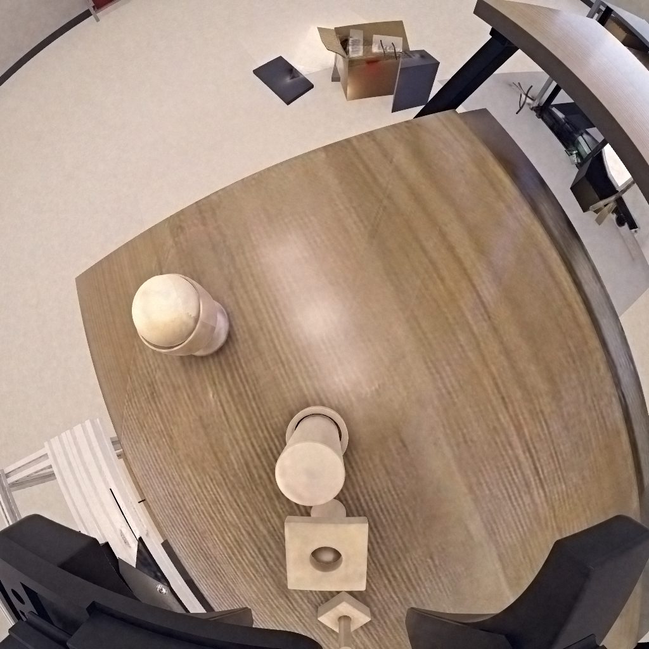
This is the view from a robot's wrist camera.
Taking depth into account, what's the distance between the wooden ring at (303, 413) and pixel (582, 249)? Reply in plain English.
A straight line from the wooden ring at (303, 413) to pixel (582, 249) would be 0.290 meters long.
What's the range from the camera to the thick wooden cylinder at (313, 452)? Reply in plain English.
The thick wooden cylinder at (313, 452) has a depth from the camera of 0.122 meters.
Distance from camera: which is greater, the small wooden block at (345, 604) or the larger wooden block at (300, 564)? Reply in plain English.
Between the small wooden block at (345, 604) and the larger wooden block at (300, 564), the object deeper in the scene is the small wooden block.
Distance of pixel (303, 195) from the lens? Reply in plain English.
The estimated depth of pixel (303, 195) from the camera is 0.241 meters.
